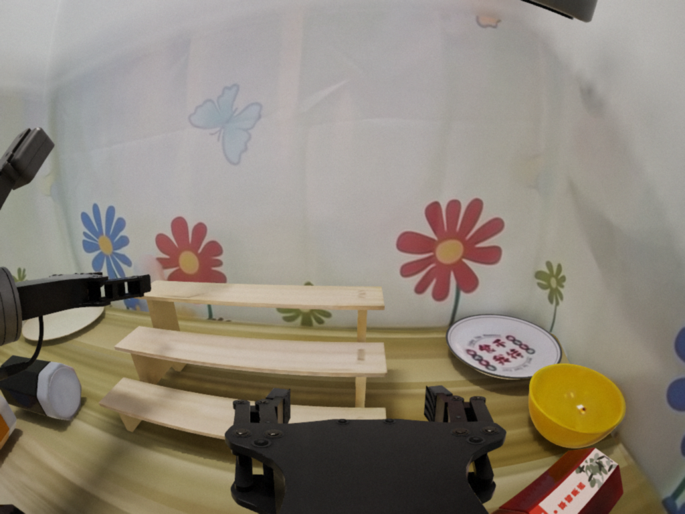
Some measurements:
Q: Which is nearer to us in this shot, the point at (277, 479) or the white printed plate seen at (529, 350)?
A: The point at (277, 479) is the nearer one.
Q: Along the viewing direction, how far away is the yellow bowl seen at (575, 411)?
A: Its depth is about 0.27 m.
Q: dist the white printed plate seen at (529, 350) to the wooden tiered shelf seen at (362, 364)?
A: My estimate is 0.30 m.
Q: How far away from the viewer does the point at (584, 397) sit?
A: I'd say 0.27 m.
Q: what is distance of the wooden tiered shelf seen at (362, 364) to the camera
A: Roughly 0.28 m from the viewpoint.
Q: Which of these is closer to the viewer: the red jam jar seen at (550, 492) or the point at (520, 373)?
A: The red jam jar seen at (550, 492) is nearer.
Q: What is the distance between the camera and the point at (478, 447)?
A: Roughly 0.07 m from the viewpoint.
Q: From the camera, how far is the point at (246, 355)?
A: 0.29 m, roughly.
